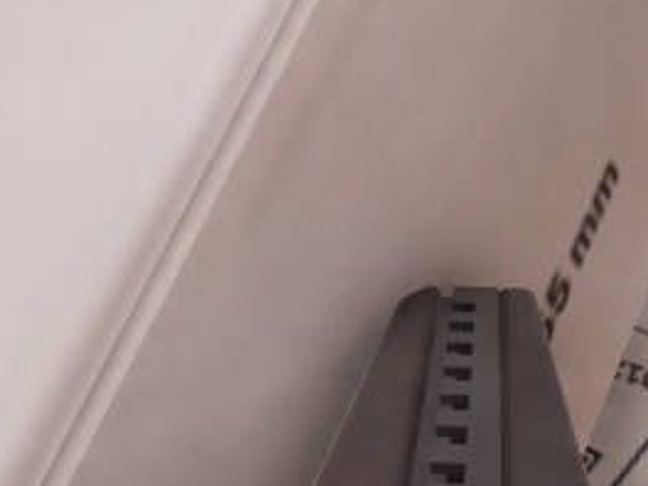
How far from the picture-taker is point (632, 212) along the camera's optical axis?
0.097 m

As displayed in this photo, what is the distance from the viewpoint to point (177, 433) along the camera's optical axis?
0.169 feet

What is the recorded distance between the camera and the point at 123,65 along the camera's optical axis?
0.197ft

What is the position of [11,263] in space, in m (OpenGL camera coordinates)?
(-0.020, -0.002, -0.057)

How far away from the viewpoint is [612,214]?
0.305 ft

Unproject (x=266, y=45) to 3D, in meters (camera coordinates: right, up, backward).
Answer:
(-0.003, 0.012, -0.052)

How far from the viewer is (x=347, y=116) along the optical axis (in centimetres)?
5.7

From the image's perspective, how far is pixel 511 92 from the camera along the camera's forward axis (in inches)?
2.81

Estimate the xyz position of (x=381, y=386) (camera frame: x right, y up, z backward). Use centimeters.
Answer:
(0.4, -1.0, -5.0)

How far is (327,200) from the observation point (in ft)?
0.188

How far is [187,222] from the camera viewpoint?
1.96 inches

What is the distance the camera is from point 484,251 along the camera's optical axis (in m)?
0.073

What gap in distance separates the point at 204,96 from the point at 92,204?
1.0cm

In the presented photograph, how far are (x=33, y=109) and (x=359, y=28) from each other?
26 mm
